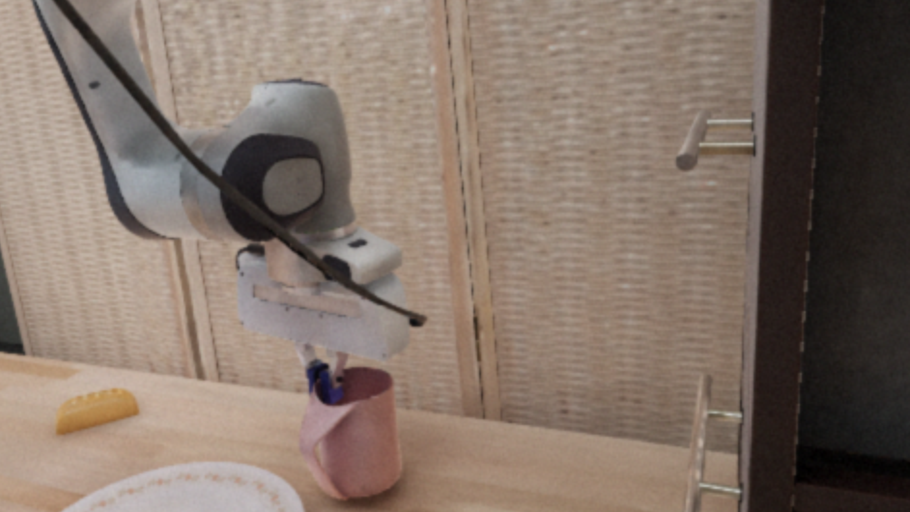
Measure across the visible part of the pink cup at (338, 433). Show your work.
Real size ≈ 9.7 cm
Edge pixels: (299, 438), (397, 428)
Size in the image = √((397 - 299)² + (438 - 428)²) = 99 px
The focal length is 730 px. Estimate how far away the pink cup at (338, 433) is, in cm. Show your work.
Distance = focal length × real size / size in the image = 730 × 9.7 / 99 = 71.5 cm
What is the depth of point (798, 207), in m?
0.25
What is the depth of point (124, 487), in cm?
73.4
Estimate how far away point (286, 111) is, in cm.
62.0
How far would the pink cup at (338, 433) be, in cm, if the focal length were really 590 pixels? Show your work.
Distance = focal length × real size / size in the image = 590 × 9.7 / 99 = 57.8 cm
